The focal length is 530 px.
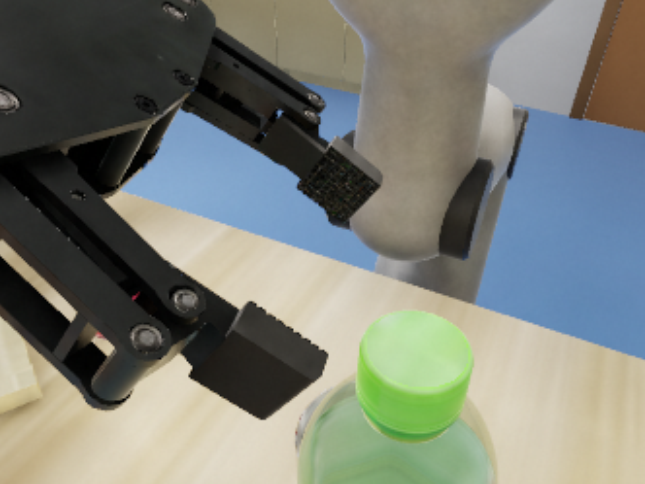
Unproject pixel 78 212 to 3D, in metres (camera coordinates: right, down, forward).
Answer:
(-0.038, -0.004, 0.087)

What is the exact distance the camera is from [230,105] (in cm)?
15.2

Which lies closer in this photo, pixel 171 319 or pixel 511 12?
pixel 171 319

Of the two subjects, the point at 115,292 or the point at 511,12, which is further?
the point at 511,12

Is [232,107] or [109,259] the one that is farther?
[232,107]

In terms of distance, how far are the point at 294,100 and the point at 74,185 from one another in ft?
0.25

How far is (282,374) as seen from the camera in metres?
0.09

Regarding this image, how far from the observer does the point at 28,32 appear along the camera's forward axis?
0.330 ft

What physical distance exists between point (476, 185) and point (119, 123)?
420 mm

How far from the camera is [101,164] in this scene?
11.6 centimetres

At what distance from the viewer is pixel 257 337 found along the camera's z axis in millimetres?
92

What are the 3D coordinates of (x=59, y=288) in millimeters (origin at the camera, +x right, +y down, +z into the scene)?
(-37, 7, 79)

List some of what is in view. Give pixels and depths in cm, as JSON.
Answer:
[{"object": "green drink bottle", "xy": [362, 481], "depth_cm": 13.7}]

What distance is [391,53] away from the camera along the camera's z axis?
41.9 centimetres

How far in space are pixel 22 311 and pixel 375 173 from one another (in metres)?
0.10

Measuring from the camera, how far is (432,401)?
123 mm

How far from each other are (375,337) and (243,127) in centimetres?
6.9

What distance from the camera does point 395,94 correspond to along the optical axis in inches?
17.40
